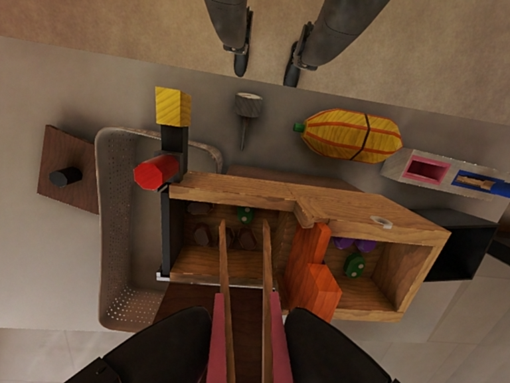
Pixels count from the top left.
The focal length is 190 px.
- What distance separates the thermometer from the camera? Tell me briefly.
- Maybe 175 mm.
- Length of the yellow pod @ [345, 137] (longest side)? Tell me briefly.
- Best guess, 68 mm.
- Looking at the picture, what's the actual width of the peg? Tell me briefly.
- 14 mm
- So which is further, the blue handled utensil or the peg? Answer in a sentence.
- The blue handled utensil is the farther one.
